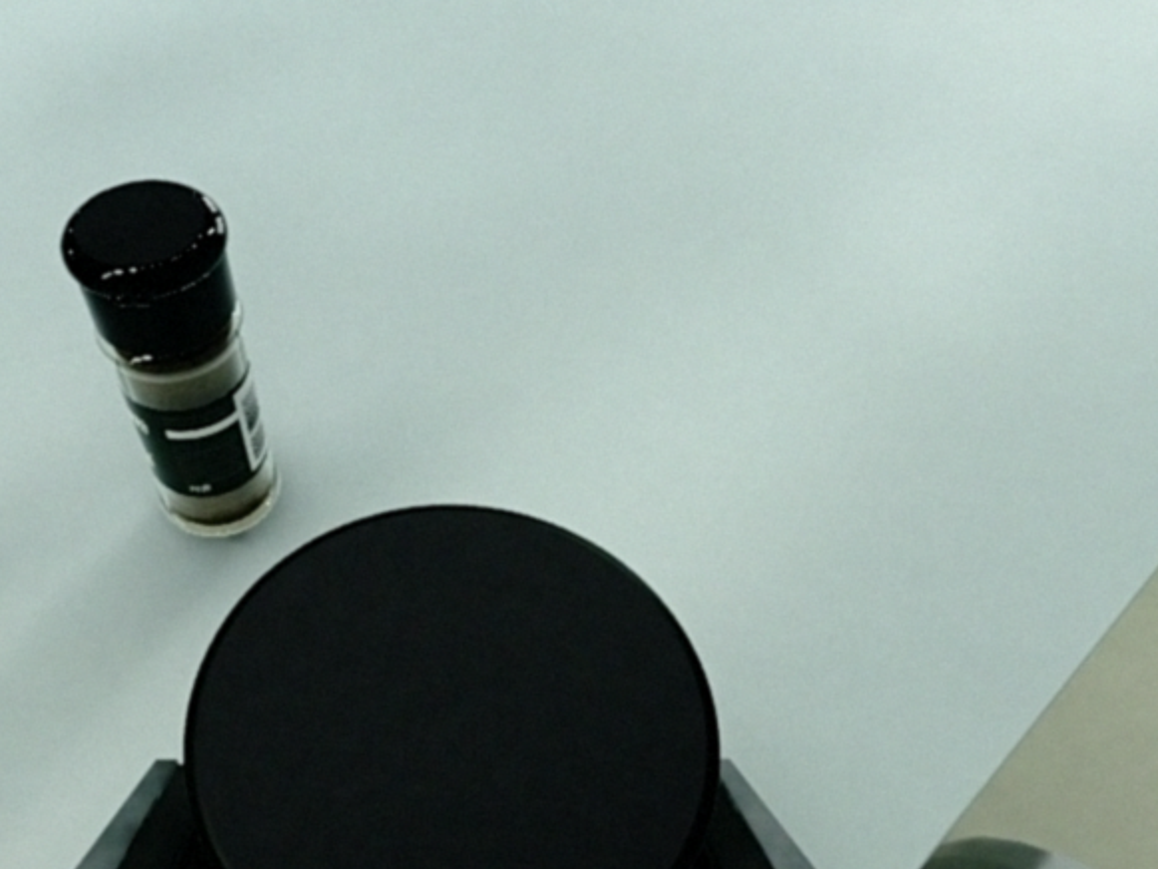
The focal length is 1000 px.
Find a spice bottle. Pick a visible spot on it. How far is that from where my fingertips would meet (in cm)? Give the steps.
Where the fingertips would meet: at (442, 769), depth ≈ 21.6 cm
Spice bottle: at (186, 435), depth ≈ 28.3 cm
Ahead = object depth − fingertip depth = 28.3 − 21.6 = 6.7 cm
Right of the fingertips ≈ -7.2 cm
Down from the fingertips ≈ -8.1 cm
Distance = √(ahead² + right² + down²) = √(6.7² + (-7.2)² + (-8.1)²) = 12.7 cm
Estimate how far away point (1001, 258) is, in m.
0.397
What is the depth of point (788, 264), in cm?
39.6
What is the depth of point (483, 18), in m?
0.496
